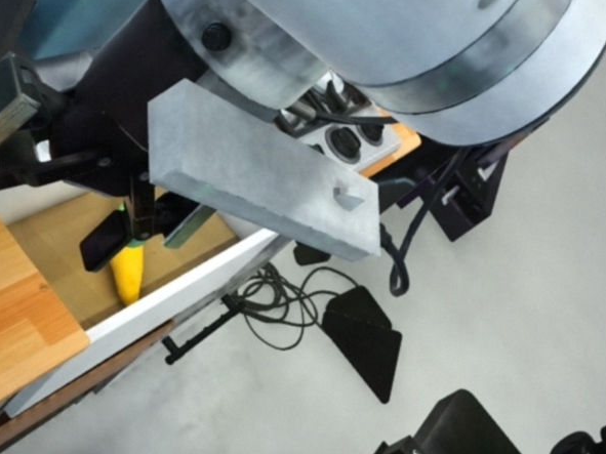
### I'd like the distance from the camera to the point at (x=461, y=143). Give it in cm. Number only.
28.8

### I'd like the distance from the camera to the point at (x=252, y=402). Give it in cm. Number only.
151.0

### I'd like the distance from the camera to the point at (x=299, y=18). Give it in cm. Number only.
23.9

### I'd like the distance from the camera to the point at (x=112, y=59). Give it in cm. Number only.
36.5

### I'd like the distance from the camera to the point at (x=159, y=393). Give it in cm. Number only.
139.1

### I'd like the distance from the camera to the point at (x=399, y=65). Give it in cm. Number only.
24.8

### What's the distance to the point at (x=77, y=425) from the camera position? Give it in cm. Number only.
126.2

